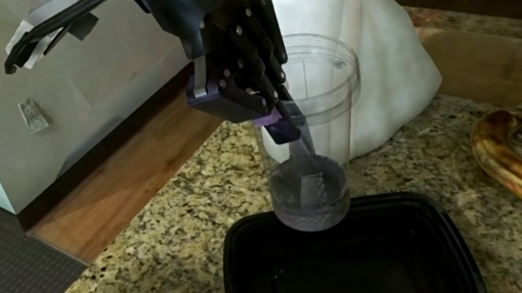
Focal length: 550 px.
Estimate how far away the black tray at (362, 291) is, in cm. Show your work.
True size: about 23.0 cm
Opposite edges: (224, 291), (471, 252)
Apparent size = sqrt((471 - 224)^2 + (291 - 252)^2) = 250 px
Distance from the camera = focal length * true size / apparent size = 550 * 23.0 / 250 = 50.6 cm
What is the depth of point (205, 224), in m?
0.637
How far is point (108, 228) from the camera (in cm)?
197.9
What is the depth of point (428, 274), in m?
0.535
